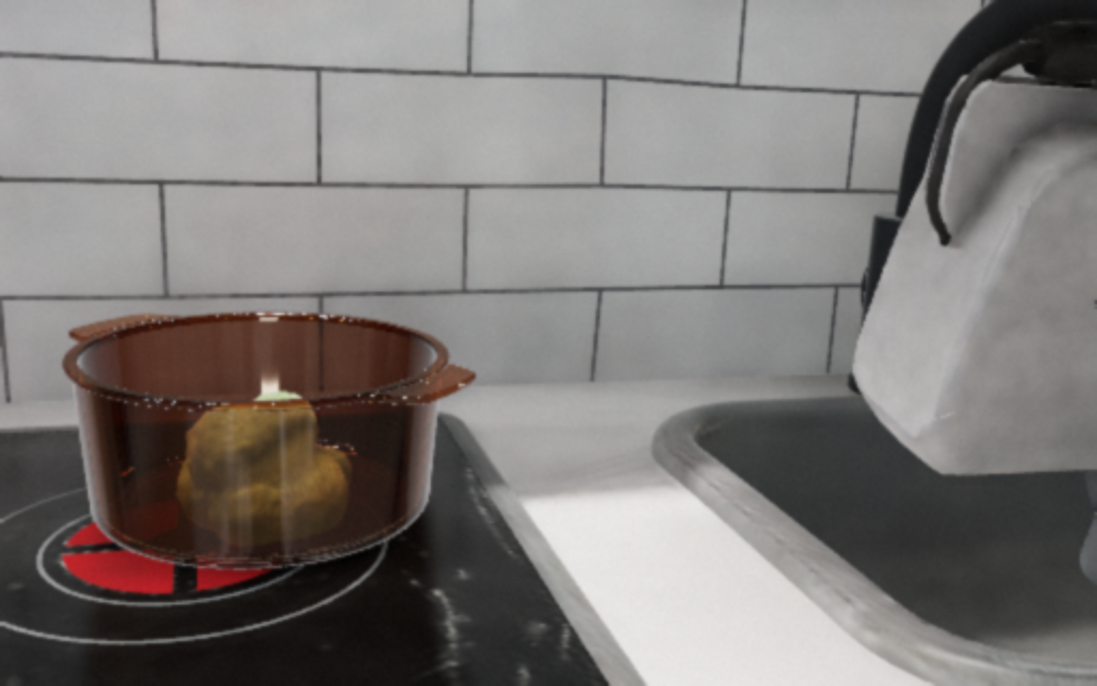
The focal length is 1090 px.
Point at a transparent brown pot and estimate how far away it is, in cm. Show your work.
Location: (166, 425)
Edges: (79, 439), (434, 439)
Span in pixels = 434 - 79 = 355 px
Actual span ≈ 7.7 cm
Depth = focal length × actual span / span in pixels = 1090 × 7.7 / 355 = 23.6 cm
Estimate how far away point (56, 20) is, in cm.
32.9
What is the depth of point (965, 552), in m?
0.39
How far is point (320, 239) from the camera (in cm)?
36.7
